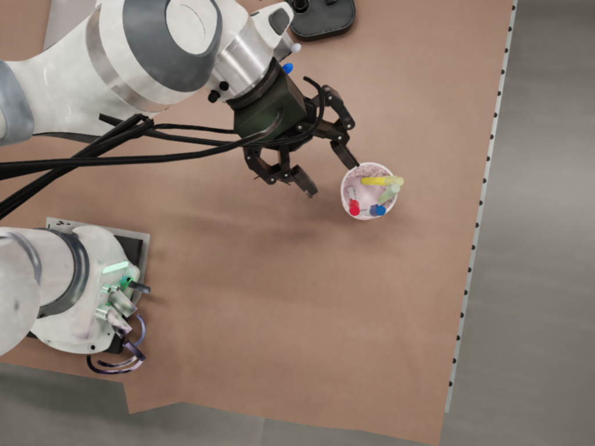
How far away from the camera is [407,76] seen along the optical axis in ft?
2.547

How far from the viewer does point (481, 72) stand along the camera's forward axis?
2.518 ft

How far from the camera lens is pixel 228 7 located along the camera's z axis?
0.419m

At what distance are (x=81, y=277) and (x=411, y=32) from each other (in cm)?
69.3

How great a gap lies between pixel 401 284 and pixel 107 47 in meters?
0.587

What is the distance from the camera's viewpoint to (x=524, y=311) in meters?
1.426

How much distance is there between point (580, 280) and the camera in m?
1.420

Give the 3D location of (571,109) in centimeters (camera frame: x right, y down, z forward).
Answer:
(92.4, -38.3, 145.6)

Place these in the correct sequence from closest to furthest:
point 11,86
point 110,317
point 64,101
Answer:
point 11,86 → point 64,101 → point 110,317

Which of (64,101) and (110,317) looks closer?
(64,101)

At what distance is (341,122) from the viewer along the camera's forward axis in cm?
55.0

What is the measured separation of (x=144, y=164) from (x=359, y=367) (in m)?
0.534

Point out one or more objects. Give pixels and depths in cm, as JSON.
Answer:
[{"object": "yellow highlighter", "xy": [367, 181], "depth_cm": 73.4}]

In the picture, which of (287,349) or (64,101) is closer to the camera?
(64,101)

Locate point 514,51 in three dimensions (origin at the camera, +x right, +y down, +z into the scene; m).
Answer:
(0.745, -0.589, 1.482)

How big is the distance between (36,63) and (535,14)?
163.0cm

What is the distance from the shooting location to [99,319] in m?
0.729

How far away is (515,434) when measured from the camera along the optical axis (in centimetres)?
140.4
